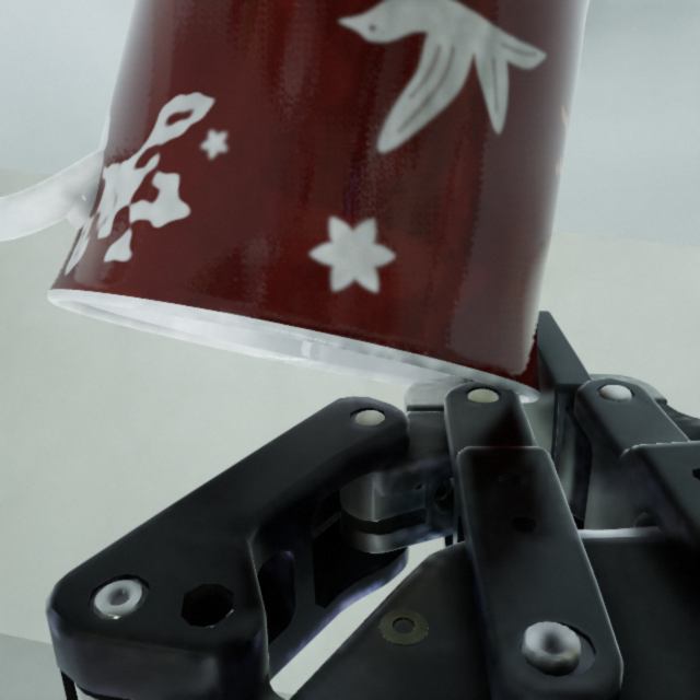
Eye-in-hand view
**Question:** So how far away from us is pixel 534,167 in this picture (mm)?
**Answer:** 131

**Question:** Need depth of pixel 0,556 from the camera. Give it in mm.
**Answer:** 431

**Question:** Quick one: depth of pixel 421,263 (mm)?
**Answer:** 117

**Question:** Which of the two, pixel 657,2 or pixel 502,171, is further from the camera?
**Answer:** pixel 657,2

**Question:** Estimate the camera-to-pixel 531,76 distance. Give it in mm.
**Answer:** 128

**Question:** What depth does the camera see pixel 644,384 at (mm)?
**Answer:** 140

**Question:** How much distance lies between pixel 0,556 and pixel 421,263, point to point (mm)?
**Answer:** 391

